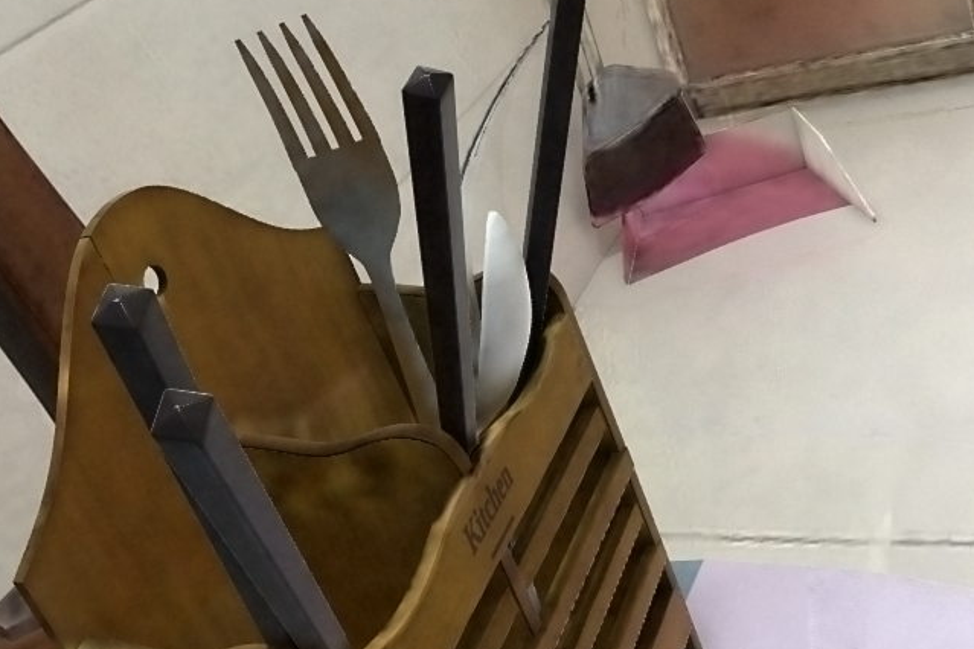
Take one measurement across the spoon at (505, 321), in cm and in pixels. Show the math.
Real size ≈ 4.4 cm
Endpoints: (501, 409), (510, 231)
Apparent size = √((510 − 501)² + (409 − 231)²) = 178 px
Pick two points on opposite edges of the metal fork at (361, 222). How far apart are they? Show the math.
Real size ≈ 2.2 cm
Endpoints: (330, 237), (400, 205)
Apparent size = √((400 − 330)² + (237 − 205)²) = 77 px
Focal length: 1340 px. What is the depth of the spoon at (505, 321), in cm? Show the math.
Distance from the camera = focal length × real size / apparent size = 1340 × 4.4 / 178 = 33.1 cm
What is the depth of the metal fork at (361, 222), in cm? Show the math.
Distance from the camera = focal length × real size / apparent size = 1340 × 2.2 / 77 = 38.3 cm
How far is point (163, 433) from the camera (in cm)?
16.8
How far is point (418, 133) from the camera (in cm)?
22.5
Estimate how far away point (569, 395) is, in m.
0.340
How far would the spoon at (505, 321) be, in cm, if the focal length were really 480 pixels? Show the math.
Distance from the camera = focal length × real size / apparent size = 480 × 4.4 / 178 = 11.9 cm
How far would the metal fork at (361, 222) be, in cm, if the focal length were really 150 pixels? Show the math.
Distance from the camera = focal length × real size / apparent size = 150 × 2.2 / 77 = 4.3 cm
